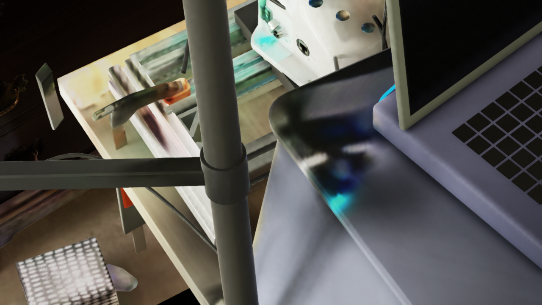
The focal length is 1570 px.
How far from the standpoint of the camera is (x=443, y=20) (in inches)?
58.15

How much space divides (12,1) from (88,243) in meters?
0.458

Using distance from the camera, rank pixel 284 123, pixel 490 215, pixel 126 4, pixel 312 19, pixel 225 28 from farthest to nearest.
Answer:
pixel 126 4
pixel 312 19
pixel 284 123
pixel 490 215
pixel 225 28

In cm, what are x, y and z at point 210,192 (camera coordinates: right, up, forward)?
(-5.5, -3.6, 142.7)

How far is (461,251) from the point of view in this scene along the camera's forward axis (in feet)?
4.882

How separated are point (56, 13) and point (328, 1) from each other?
67.5cm

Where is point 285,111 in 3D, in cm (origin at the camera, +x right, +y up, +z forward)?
(1.4, 4.2, 160.0)

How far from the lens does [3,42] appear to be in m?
2.306

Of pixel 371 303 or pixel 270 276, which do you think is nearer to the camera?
pixel 371 303

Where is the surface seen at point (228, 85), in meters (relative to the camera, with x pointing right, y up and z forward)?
(-0.035, 0.056, 1.315)

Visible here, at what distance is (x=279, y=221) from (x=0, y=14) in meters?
0.791

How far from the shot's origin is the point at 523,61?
1581 mm

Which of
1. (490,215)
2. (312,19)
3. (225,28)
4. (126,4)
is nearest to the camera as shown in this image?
(225,28)

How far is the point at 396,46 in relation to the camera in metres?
1.450

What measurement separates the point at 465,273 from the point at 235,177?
9.56 inches

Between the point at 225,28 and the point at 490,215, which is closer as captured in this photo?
the point at 225,28

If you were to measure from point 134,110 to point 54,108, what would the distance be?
17.9cm

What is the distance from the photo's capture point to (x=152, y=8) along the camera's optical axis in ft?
8.066

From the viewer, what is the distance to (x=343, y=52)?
1782 mm

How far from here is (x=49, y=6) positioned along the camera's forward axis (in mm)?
2315

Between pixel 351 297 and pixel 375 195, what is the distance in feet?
0.347

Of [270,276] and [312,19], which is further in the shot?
[312,19]

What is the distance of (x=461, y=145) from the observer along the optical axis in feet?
4.981
